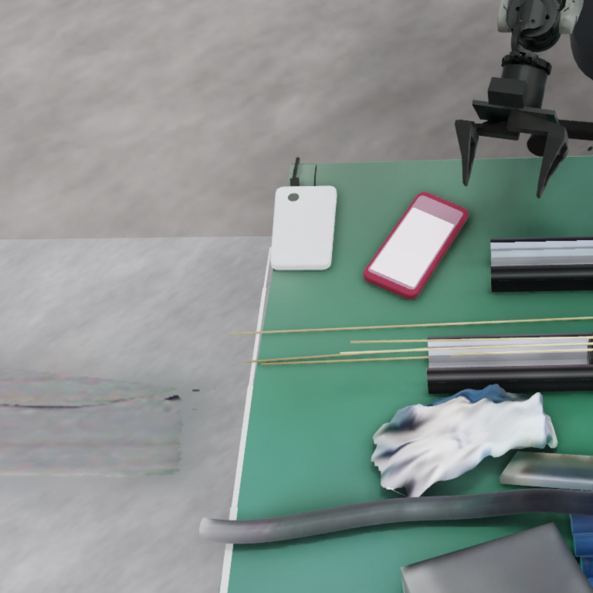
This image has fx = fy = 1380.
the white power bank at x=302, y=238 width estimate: 9cm
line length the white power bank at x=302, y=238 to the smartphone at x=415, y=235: 15cm
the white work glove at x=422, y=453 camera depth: 159cm
